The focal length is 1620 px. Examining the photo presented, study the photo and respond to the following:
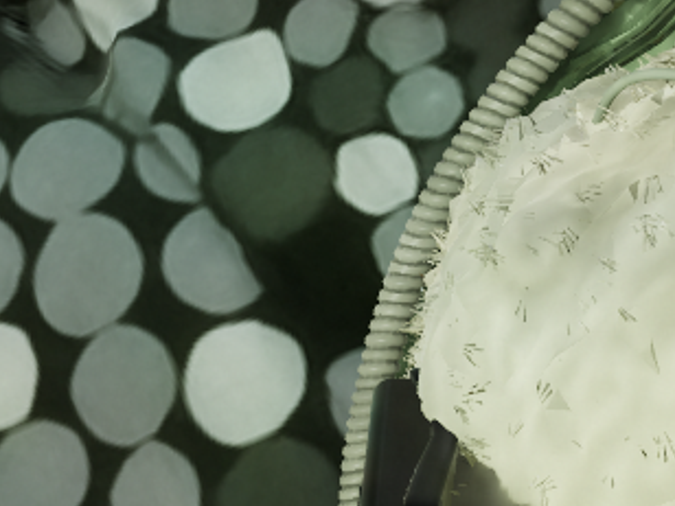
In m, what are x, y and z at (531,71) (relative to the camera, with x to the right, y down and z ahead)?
(0.034, -0.032, 0.289)

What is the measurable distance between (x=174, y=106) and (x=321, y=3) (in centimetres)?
6.6

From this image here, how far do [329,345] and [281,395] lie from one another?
0.024 metres

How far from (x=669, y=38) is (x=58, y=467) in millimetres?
353

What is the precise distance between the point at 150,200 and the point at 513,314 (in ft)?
1.507

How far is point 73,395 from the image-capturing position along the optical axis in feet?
1.951

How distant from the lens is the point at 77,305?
597 mm

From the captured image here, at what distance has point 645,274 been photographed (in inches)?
5.14

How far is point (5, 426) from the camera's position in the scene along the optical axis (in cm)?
60.7

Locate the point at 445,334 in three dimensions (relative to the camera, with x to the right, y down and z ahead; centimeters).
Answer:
(1.0, 0.7, 14.9)

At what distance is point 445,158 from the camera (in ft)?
0.970

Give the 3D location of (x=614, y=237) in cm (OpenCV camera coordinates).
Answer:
(2.3, -0.1, 13.6)

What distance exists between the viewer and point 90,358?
0.593 metres

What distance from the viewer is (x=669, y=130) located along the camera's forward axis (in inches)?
5.70

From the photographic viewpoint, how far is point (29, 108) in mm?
631

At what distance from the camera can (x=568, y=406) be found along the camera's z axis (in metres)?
0.132
